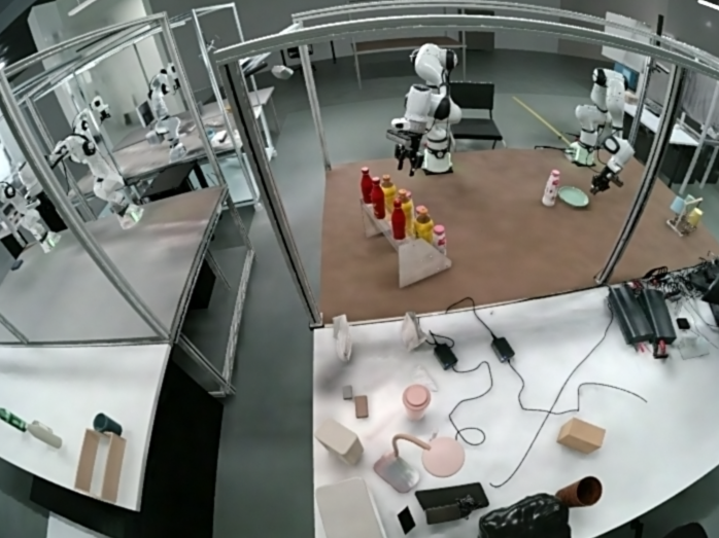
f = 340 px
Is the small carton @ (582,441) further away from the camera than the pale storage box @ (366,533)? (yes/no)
yes
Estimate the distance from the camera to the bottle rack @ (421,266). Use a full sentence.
Measured from the camera, the bottle rack @ (421,266) is 1.287 metres away.
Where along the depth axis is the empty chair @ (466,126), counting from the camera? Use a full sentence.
The depth of the empty chair @ (466,126) is 2.851 metres.
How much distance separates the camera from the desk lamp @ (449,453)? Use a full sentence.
The desk lamp @ (449,453) appears at a camera distance of 0.594 metres.
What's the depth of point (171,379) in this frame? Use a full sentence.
Along the camera's viewing axis, point (171,379) is 1.327 metres out.
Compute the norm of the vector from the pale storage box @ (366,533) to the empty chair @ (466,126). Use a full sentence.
Between the pale storage box @ (366,533) and the empty chair @ (466,126), the distance is 3.128 metres.
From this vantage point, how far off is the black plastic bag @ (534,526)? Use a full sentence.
The camera sees the black plastic bag @ (534,526) at a depth of 0.587 metres.
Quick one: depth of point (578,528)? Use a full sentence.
The distance from the camera to point (578,528) is 0.622 metres.
